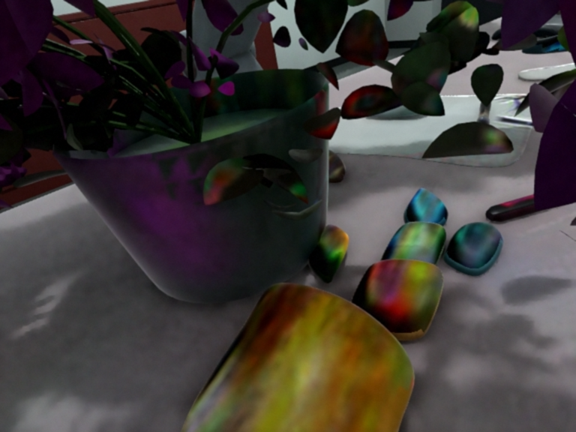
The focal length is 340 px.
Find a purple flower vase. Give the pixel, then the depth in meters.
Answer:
[229, 218], 0.172 meters

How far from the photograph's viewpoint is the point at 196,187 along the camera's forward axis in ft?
0.514

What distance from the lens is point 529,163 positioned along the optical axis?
11.44 inches

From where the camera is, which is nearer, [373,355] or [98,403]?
[373,355]

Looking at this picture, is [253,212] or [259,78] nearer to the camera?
[253,212]

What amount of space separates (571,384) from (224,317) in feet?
0.547

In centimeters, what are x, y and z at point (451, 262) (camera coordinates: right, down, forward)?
(9.8, 2.8, 20.3)

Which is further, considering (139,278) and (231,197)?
(139,278)

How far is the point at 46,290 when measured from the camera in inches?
10.14

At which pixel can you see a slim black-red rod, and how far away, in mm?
(508, 214), 230 mm

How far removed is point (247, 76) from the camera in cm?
28.0

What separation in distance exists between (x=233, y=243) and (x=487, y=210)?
0.585 ft

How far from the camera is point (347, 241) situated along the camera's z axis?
0.228m

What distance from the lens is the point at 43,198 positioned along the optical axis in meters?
0.416

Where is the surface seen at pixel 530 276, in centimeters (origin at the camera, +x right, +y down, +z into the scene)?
(13.5, 3.4, 18.9)

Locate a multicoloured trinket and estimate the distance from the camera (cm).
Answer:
(325,271), 21.1 cm

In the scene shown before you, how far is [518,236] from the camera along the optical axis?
21.8cm

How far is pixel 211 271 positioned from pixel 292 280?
0.179 ft

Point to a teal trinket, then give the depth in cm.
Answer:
(466, 243), 20.9 cm

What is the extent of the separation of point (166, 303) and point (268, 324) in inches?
3.60

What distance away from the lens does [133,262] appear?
0.268 m
